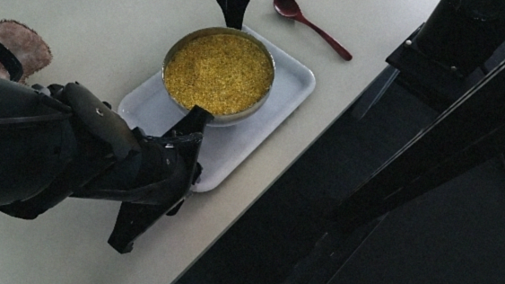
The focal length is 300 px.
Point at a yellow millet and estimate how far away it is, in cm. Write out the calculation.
Pixel: (214, 105)
Endpoints: (166, 75), (271, 75)
Size in pixels = 271 - 166 = 105 px
Actual size: about 14.3 cm
Depth = focal length * actual size / size in pixels = 300 * 14.3 / 105 = 40.9 cm
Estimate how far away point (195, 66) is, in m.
0.42
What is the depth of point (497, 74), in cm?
13.4
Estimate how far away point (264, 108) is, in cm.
45.5
